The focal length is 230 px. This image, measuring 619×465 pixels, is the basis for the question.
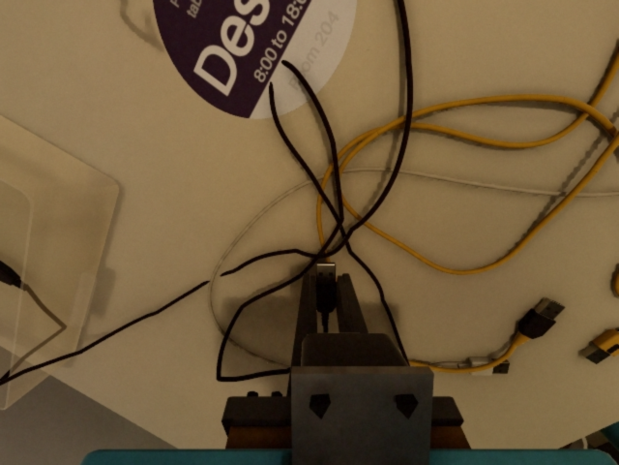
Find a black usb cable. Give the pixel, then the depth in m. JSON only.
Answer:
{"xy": [394, 177], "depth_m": 0.140}

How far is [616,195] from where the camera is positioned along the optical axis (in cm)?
14.7

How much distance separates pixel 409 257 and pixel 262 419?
0.145m

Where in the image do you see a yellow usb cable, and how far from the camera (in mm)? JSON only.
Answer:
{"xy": [609, 150], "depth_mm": 132}

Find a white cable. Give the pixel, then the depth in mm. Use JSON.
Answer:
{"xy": [480, 185], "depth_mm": 153}

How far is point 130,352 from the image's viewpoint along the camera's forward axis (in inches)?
9.65

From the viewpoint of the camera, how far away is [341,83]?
0.146 meters

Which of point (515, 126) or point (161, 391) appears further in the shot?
point (161, 391)

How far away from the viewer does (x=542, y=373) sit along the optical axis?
0.199 metres

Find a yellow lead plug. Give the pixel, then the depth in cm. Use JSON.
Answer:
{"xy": [611, 347], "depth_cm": 17.6}

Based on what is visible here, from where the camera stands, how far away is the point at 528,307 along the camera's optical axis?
181 millimetres

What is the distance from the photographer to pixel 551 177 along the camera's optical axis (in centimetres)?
15.0

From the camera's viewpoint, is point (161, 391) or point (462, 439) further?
point (161, 391)

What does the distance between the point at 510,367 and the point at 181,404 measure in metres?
0.332

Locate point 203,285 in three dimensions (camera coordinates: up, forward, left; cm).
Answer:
(-4.6, 20.5, 9.3)

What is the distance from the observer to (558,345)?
0.619ft

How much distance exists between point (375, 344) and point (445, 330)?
0.179m

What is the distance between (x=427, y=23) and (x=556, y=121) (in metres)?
0.097

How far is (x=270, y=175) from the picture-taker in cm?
16.9

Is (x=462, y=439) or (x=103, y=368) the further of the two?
(x=103, y=368)

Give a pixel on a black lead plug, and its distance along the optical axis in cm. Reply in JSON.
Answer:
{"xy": [328, 292], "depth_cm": 14.4}

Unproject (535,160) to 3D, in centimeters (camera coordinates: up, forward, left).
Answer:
(4.6, 14.8, -14.3)
